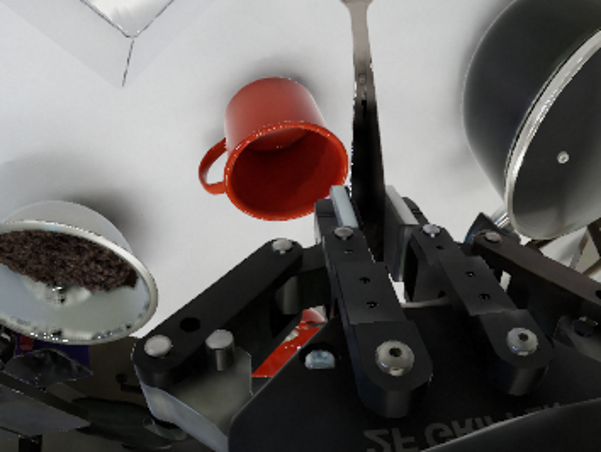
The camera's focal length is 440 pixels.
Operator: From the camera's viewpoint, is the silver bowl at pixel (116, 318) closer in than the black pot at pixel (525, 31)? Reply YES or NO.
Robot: NO.
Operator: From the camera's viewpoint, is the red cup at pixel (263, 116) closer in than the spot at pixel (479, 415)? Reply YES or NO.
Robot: NO.
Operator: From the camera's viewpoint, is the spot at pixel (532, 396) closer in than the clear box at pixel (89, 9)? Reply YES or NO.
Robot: YES.
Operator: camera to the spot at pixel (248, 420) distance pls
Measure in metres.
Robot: Roughly 0.070 m.
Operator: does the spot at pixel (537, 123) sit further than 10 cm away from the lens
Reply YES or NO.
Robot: YES.
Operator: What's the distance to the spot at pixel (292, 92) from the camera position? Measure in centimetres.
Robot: Roughly 31.7 cm.
